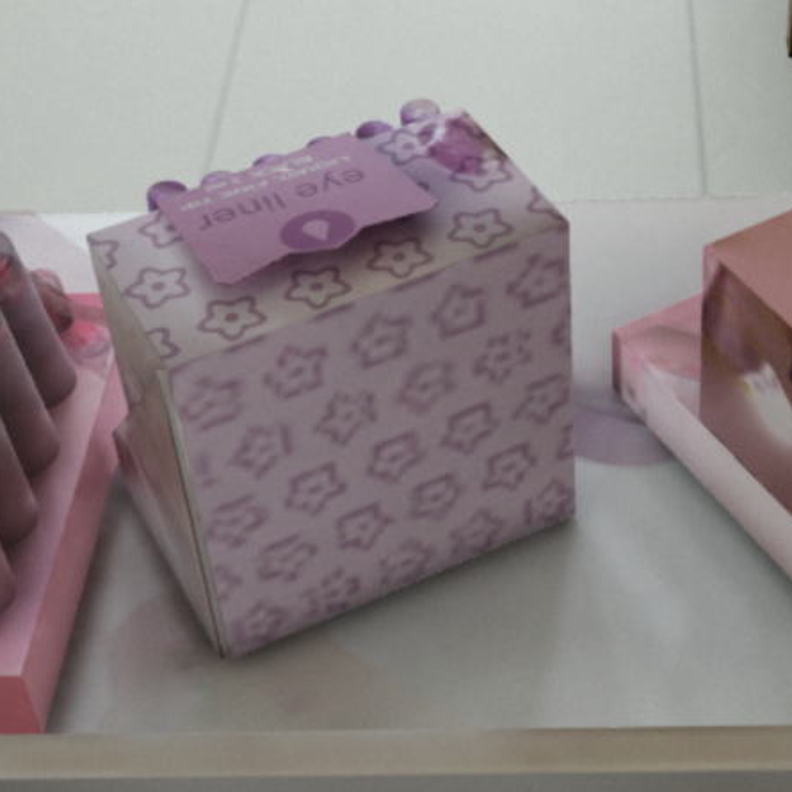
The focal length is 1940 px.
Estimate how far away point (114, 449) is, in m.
0.680
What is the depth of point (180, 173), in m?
2.545
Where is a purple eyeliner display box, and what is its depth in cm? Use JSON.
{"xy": [424, 266], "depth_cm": 55.5}
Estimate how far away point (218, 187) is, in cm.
58.3
